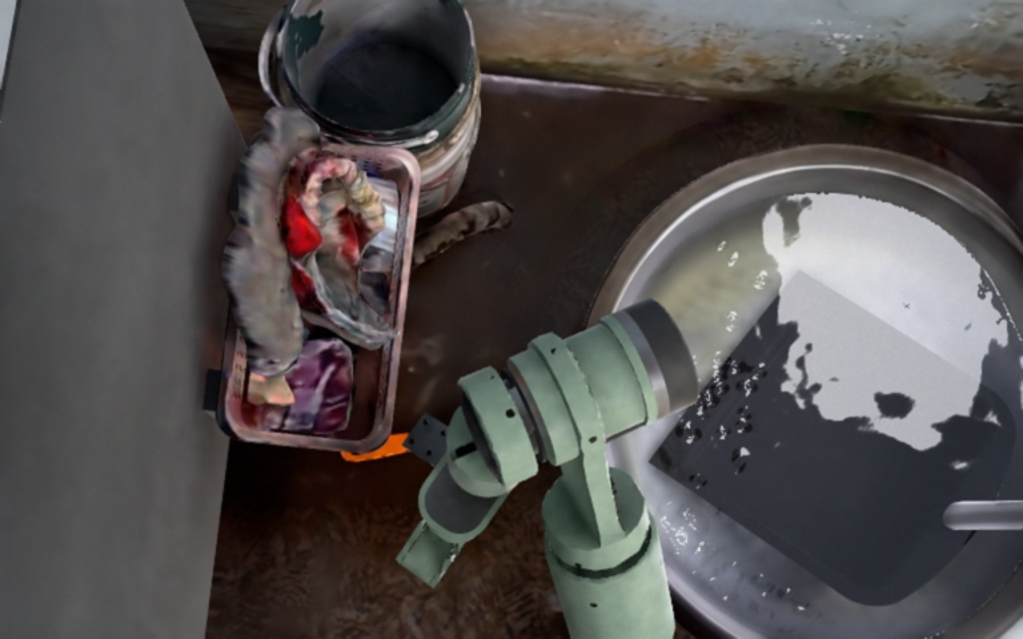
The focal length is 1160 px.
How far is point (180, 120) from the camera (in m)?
0.811
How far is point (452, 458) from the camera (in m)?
0.592
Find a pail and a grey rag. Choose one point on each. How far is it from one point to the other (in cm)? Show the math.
Pail: pixel (450, 144), depth ~ 112.8 cm
Grey rag: pixel (249, 277), depth ~ 88.0 cm
Offset in the image plane ~ 19.6 cm
Depth offset = 112.8 - 88.0 = 24.8 cm
Distance = sqrt(offset in the image plane**2 + depth offset**2) = sqrt(19.6**2 + 24.8**2) = 31.6 cm
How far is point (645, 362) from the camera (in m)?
0.534
